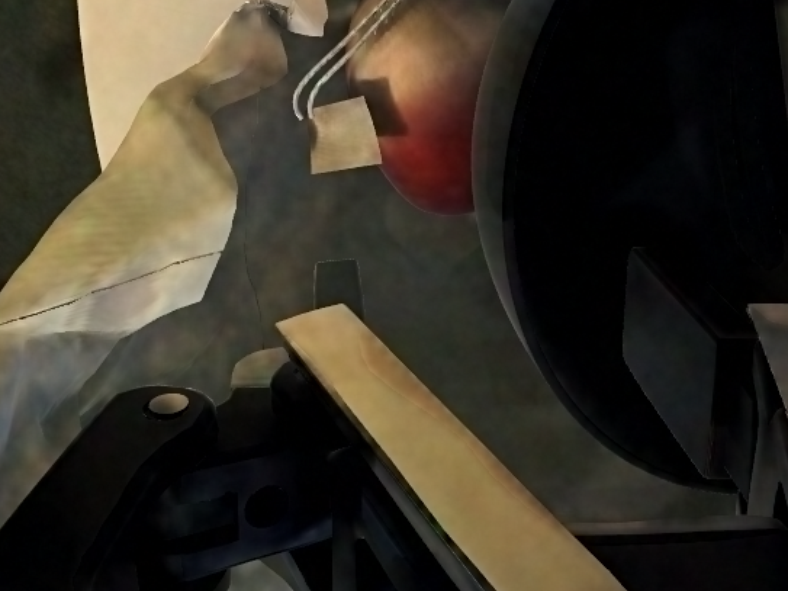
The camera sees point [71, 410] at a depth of 9.8 in.
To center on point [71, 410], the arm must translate left.
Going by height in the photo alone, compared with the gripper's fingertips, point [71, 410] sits lower.
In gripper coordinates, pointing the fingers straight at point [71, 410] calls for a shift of 3.5 in to the left and 2.3 in down.
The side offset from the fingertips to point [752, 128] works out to 3.7 in to the right.
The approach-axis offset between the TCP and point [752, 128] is 4.3 in.
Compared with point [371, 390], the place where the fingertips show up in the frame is higher.
